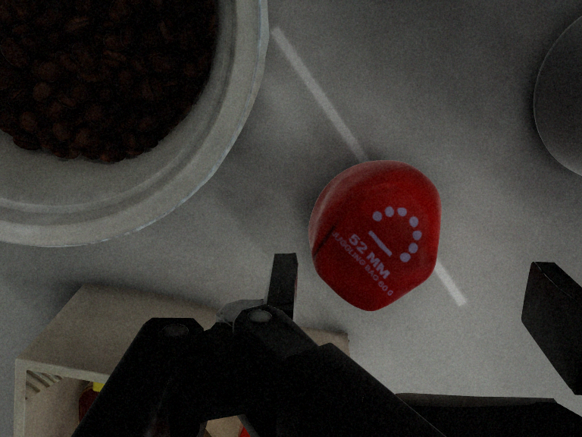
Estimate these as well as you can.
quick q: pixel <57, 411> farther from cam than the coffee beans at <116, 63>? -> yes
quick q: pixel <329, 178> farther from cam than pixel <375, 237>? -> yes
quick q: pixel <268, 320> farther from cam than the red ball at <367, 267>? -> no
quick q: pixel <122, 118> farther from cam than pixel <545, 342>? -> yes
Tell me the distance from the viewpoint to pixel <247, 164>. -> 0.231 m
